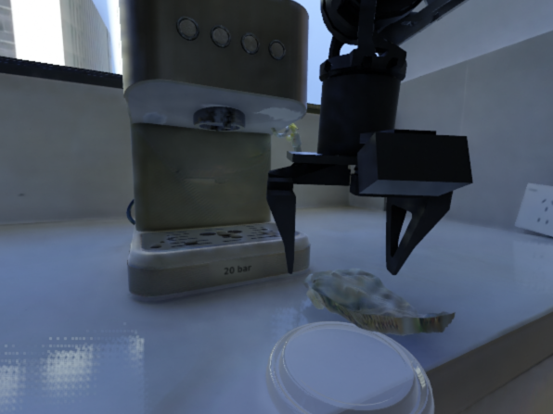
Q: Guess how far the white wall socket near column 543, row 202 is from the lens.
A: 47 centimetres
B: 17 centimetres
C: 29 centimetres
D: 79 centimetres
A: A
Q: Next, the distance between the white wall socket near column 543, row 202 and the drip tray near column 189, row 235.
A: 60 centimetres
B: 123 centimetres
C: 252 centimetres
A: A
Q: Which of these two is further from the camera: the large crumpled sheet near column 360, row 302, the point at column 171, row 156?
A: the large crumpled sheet near column 360, row 302
B: the point at column 171, row 156
A: B
Q: Which is at less depth: the point at column 191, row 12 or the drip tray near column 189, row 235?
A: the point at column 191, row 12
B: the drip tray near column 189, row 235
A: A
